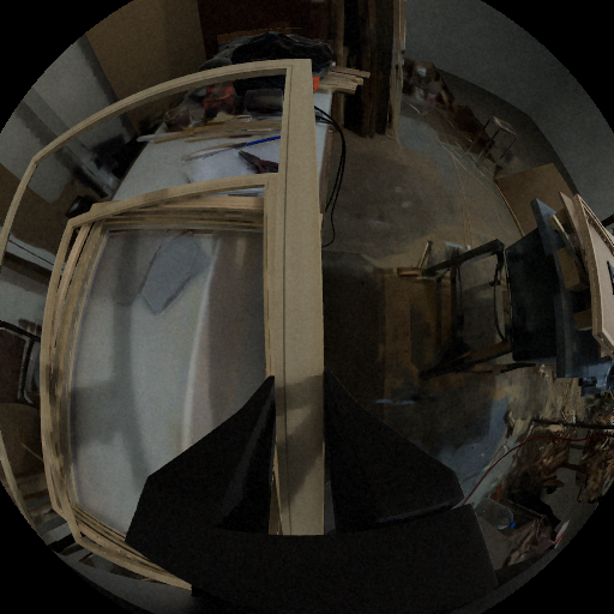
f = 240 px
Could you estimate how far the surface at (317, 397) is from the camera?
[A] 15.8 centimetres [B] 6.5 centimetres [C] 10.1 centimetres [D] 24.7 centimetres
[C]
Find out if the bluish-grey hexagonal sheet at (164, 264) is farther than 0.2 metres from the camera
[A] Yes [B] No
[A]
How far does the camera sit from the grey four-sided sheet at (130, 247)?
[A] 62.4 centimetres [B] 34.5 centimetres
[B]
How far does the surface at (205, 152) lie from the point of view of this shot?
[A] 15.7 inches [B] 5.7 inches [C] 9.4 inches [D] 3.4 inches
[A]
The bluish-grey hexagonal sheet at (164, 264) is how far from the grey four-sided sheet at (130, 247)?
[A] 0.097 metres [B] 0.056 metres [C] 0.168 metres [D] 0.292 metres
[A]
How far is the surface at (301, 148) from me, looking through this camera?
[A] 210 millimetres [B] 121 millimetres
[B]
